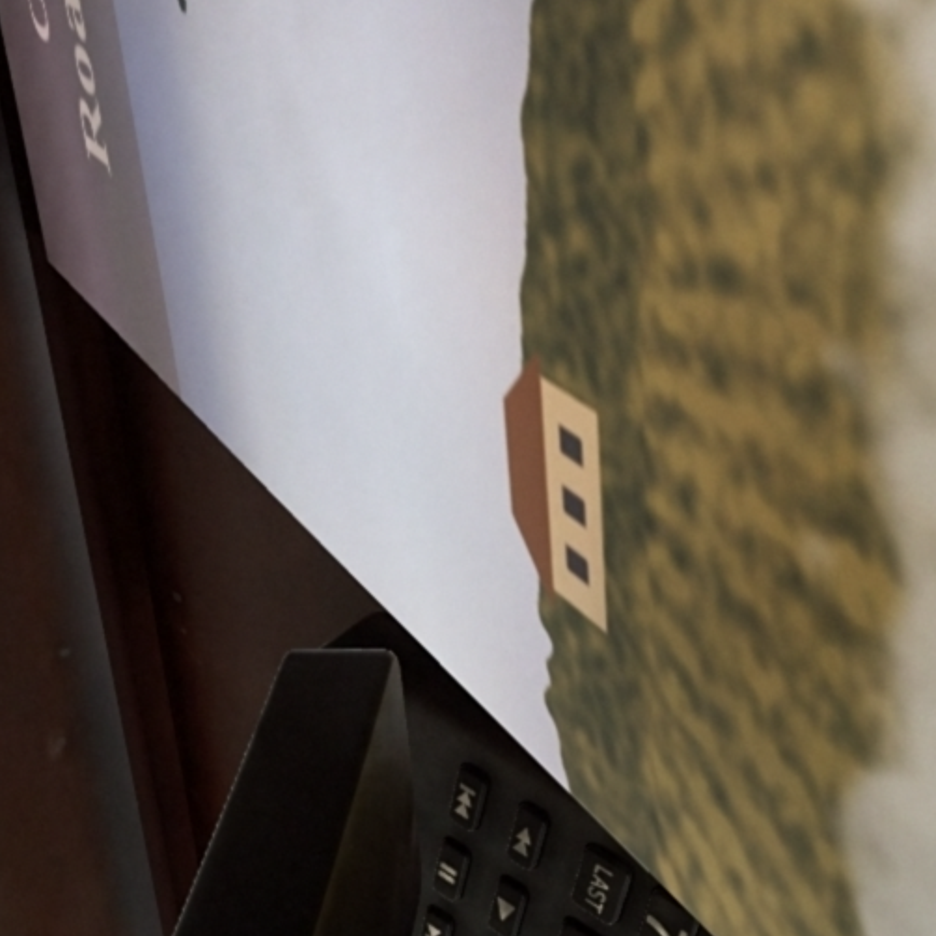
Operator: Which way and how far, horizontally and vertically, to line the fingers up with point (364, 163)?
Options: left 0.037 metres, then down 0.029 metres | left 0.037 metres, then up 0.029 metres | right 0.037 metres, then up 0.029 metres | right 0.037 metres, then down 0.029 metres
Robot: left 0.037 metres, then up 0.029 metres
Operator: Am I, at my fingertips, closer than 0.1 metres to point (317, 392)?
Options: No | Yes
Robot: Yes
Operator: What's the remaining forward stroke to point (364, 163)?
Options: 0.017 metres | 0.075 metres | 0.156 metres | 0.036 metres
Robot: 0.036 metres
